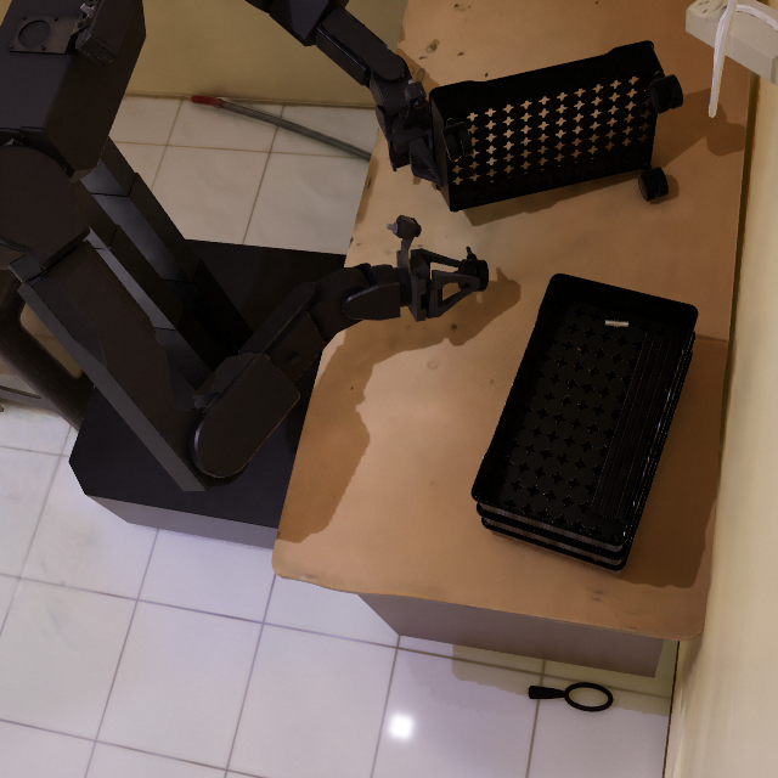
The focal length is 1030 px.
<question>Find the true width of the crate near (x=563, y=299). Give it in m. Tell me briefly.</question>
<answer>0.19 m</answer>
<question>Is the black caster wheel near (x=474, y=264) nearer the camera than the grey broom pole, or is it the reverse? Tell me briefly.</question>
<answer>It looks like the black caster wheel is nearer.</answer>
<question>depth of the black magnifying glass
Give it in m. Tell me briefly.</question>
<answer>It's 1.97 m away.</answer>
